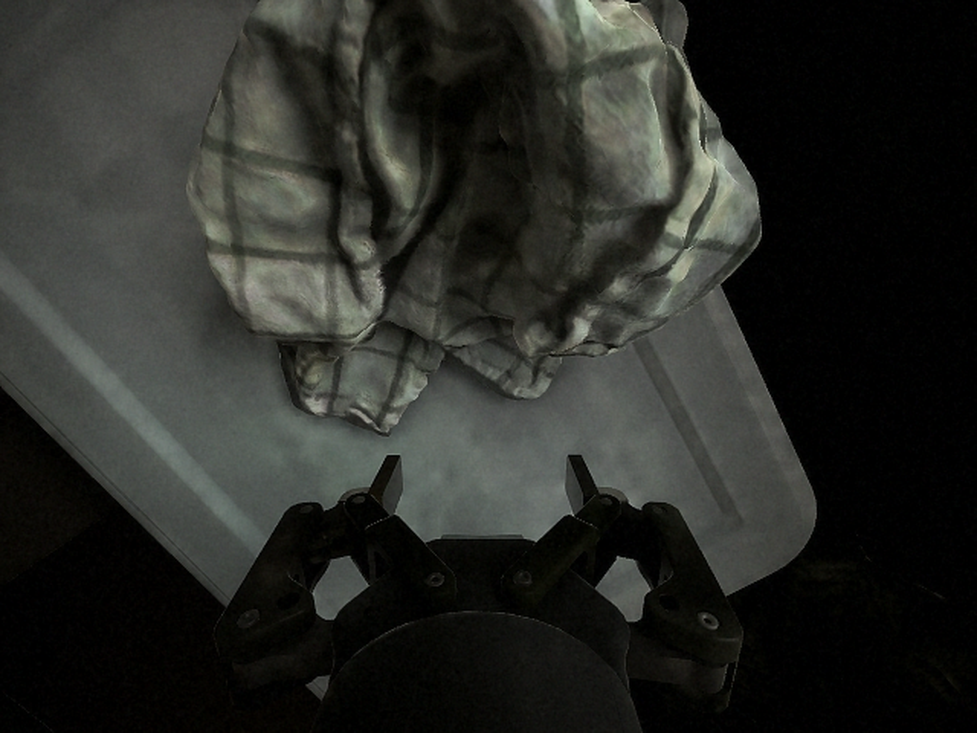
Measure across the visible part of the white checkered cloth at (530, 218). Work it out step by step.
True size ~ 21.0 cm
Edge pixels: (195, 218), (759, 218)
Size in pixels = 759 - 195 = 564 px
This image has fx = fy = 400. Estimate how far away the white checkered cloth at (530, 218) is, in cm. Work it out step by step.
Depth = focal length * true size / size in pixels = 400 * 21.0 / 564 = 14.9 cm
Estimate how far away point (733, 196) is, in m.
0.13
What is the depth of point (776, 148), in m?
0.33
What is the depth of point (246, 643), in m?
0.10
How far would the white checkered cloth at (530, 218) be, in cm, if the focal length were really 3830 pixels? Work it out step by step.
Depth = focal length * true size / size in pixels = 3830 * 21.0 / 564 = 142.6 cm
